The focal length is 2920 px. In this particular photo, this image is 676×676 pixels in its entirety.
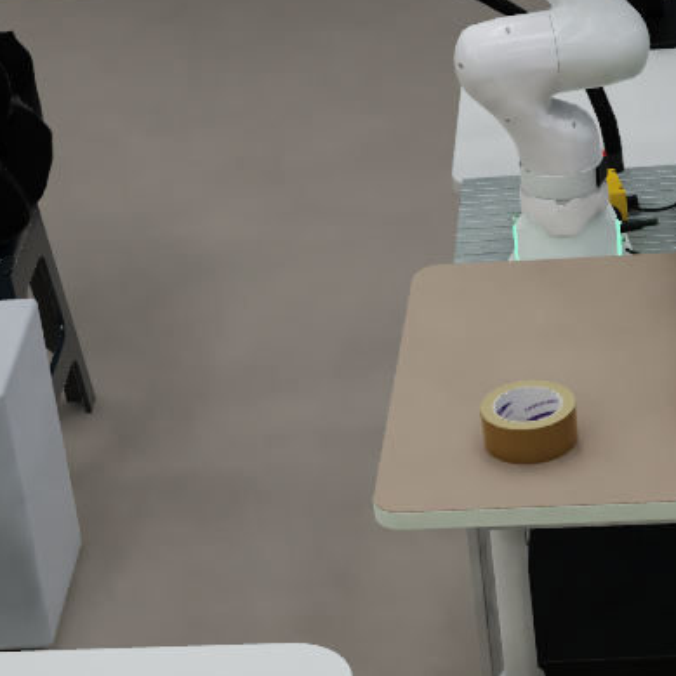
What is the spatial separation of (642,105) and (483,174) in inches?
12.60

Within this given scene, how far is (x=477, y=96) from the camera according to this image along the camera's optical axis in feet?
12.604

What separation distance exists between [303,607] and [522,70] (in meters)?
1.292

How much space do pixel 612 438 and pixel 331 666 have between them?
480 mm

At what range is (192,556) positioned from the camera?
4.963 meters

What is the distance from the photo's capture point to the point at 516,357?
3586mm

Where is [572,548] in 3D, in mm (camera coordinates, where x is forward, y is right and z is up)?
(4426, 356, -319)

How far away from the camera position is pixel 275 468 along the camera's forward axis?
17.022 ft

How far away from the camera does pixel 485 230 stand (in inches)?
164.86

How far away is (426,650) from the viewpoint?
15.222 ft

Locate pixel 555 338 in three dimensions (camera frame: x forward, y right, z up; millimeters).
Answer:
(3618, 269, 0)

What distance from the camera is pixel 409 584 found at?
189.44 inches

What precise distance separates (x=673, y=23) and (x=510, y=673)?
145.6 cm

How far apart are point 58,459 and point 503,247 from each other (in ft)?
3.553

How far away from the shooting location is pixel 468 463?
3.380 metres

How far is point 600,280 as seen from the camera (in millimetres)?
3737

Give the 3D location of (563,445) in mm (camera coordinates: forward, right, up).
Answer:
(3364, 260, -124)
